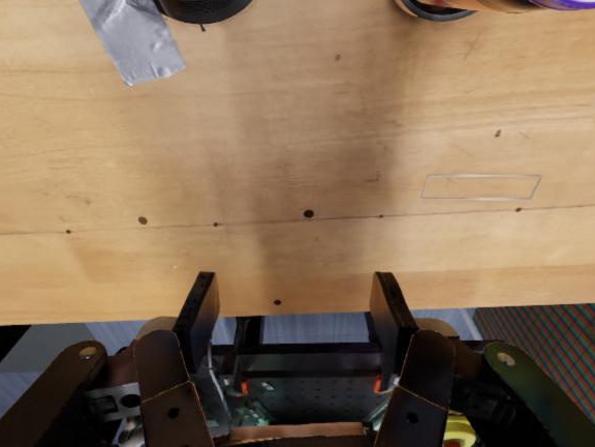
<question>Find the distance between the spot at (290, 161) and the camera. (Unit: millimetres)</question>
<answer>269</answer>
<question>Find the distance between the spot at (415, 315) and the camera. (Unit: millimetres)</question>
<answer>1766</answer>
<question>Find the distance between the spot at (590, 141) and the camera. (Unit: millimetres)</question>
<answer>262</answer>
